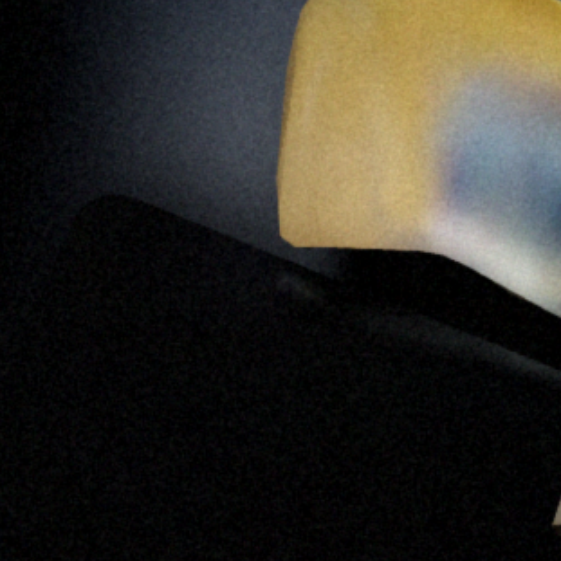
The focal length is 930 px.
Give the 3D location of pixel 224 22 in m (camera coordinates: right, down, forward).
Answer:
(-0.011, -0.051, 0.182)

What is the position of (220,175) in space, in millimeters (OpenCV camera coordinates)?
(-12, -20, 178)

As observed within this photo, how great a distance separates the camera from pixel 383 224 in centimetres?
14.0

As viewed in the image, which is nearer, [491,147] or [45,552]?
[491,147]

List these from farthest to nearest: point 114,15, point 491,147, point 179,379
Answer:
point 114,15 → point 179,379 → point 491,147

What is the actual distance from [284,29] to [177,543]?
0.317 feet

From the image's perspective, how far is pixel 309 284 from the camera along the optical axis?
0.525 ft

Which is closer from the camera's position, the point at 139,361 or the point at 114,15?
the point at 139,361

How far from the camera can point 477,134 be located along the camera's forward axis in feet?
0.455

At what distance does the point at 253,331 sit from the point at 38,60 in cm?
7.9

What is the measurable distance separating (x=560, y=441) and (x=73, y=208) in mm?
100

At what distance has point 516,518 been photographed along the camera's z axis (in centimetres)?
14.7

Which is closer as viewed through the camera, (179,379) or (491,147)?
(491,147)

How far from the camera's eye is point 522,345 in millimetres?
161

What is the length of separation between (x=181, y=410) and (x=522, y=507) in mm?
57

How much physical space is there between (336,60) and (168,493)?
77mm

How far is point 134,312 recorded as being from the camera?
0.167m

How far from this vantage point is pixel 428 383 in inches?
6.02

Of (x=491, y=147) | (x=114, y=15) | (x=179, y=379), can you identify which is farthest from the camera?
(x=114, y=15)

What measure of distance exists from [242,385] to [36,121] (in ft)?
0.242

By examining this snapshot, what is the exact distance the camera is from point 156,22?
0.186 metres

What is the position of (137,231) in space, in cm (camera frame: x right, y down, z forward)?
(-2.6, -0.9, 16.9)

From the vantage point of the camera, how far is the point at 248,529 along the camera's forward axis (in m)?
0.157
